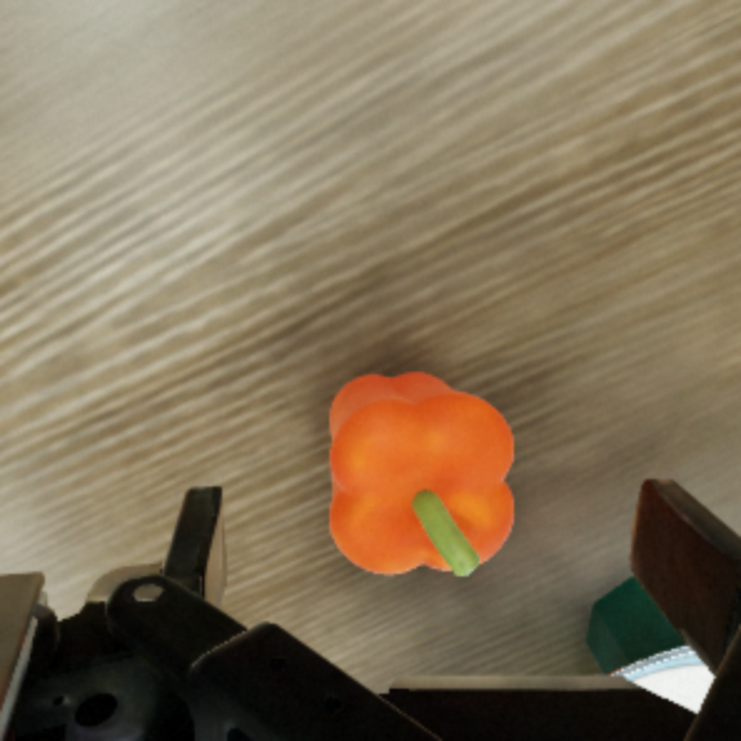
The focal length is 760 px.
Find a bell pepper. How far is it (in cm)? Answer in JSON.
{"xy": [407, 457], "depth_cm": 17.3}
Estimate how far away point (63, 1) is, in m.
0.193
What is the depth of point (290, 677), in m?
0.088
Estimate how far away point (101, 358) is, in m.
0.223
